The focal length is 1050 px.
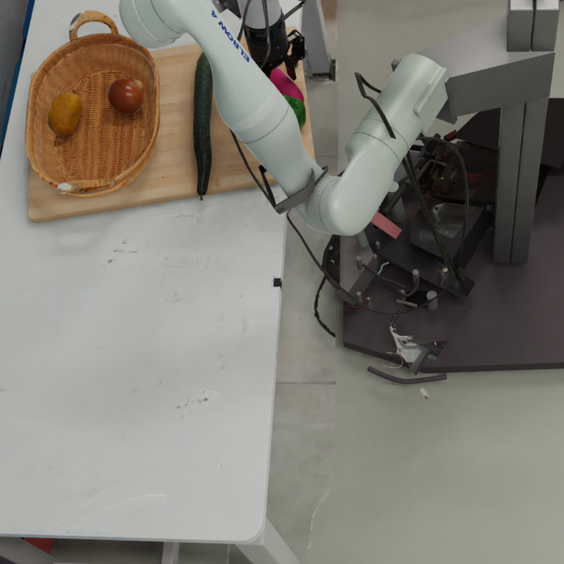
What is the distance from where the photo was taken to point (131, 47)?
6.878ft

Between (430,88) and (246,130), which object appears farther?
(430,88)

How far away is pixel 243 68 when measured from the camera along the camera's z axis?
4.875ft

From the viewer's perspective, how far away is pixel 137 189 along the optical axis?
202.0cm

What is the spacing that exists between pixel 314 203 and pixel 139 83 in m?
0.628

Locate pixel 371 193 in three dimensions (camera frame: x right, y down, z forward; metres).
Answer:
(0.141, -0.139, 1.641)

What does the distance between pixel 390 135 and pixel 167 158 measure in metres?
0.553

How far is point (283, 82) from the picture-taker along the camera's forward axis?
2.033 metres

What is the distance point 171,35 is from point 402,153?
0.439 meters

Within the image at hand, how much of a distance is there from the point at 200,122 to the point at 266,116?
527 millimetres

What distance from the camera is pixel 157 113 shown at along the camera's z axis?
1.997m

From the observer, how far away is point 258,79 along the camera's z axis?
150.6 cm

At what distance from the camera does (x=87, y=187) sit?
6.229ft

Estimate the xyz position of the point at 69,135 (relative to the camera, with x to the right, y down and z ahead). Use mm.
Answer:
(-425, -293, 2090)

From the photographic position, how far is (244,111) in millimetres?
1509

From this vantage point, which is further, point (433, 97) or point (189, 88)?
point (189, 88)
